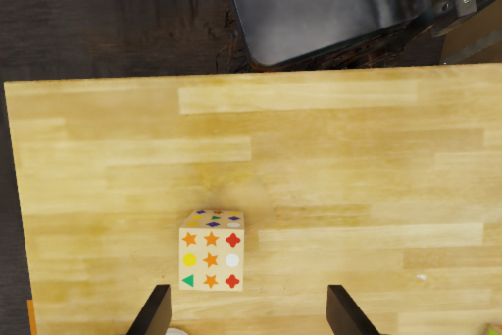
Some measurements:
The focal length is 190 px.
Question: Give the two-axis move, ignoring depth, that centers the gripper on the spot at <377, 122>. Use cm.
Answer: Approximately 15.0 cm right and 11.4 cm up.

Question: In the image seen by the wrist camera, must the arm shift upward or downward to aim at the spot at <326, 83>?
Answer: Needs to go up.

Question: How far does the multicolour puzzle cube seen at <221, 267> lie from the point of view of this shot? Use cm.
Answer: Looks like 16.3 cm.

Question: how far forward must the claw go to be level with the spot at <377, 122>
Use cm.
Answer: Approx. 10.7 cm.

Question: Determine the left-right offset of the multicolour puzzle cube seen at <221, 267> from the fingertips. Use cm.
Answer: About 2.0 cm left.

Question: Relative to the gripper, how far over to the left or right is the spot at <326, 83>? Use cm.
Answer: Maybe 9.1 cm right.

